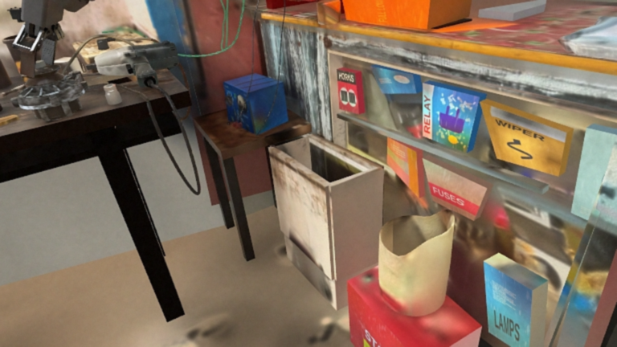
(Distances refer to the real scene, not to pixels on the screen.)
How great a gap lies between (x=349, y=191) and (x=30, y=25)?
76.0 centimetres

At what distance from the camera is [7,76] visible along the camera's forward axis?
1127 millimetres

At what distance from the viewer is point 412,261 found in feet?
2.732

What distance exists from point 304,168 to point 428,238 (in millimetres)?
372

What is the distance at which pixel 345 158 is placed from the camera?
1168 millimetres

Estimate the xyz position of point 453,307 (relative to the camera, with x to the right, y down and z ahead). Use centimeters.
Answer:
(34.7, 32.0, 94.5)

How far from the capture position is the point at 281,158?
117.7 cm

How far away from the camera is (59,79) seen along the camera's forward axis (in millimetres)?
821

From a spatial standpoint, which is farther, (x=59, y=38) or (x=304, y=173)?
(x=304, y=173)

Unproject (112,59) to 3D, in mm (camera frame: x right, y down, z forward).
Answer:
(-519, -304, 1047)

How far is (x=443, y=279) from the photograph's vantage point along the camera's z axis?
0.879 meters

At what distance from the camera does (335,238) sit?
1.071 meters

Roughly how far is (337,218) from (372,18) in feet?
1.639

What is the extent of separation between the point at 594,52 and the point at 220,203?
135.2 cm

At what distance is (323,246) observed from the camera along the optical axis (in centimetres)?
112.3

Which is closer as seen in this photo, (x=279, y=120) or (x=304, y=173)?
(x=304, y=173)

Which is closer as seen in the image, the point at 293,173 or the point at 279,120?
the point at 293,173
